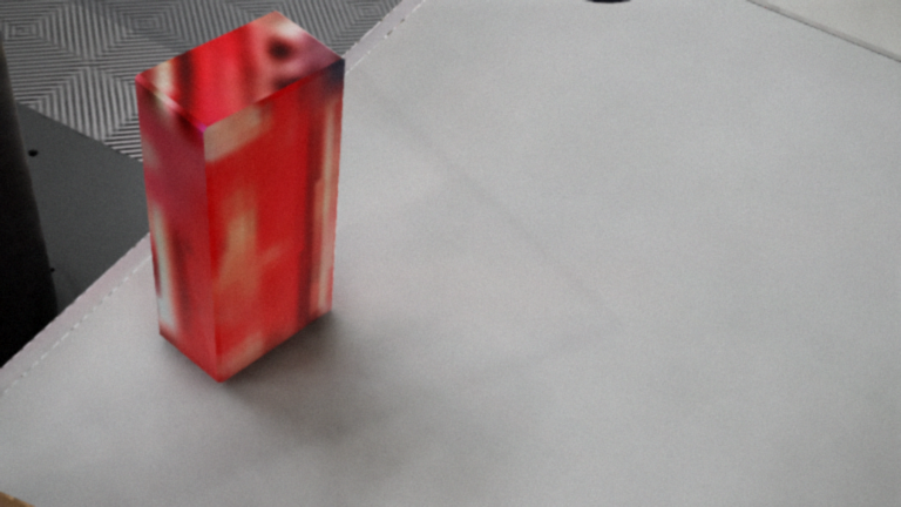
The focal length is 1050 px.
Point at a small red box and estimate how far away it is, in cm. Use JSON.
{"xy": [250, 251], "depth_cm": 25.6}
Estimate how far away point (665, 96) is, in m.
0.401
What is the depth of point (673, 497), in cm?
28.2
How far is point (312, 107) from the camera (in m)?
0.241
